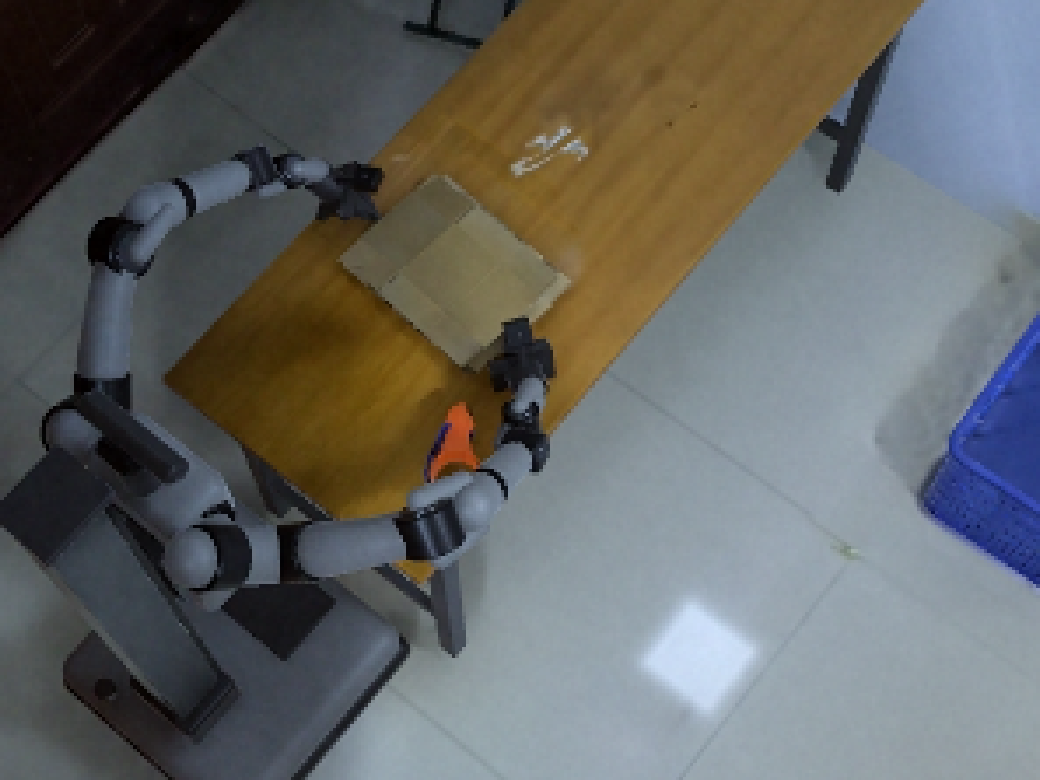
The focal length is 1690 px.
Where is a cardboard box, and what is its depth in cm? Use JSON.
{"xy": [449, 274], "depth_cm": 276.3}
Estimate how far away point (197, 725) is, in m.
3.01
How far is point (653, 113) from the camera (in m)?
2.89
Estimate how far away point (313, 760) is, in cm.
315.2
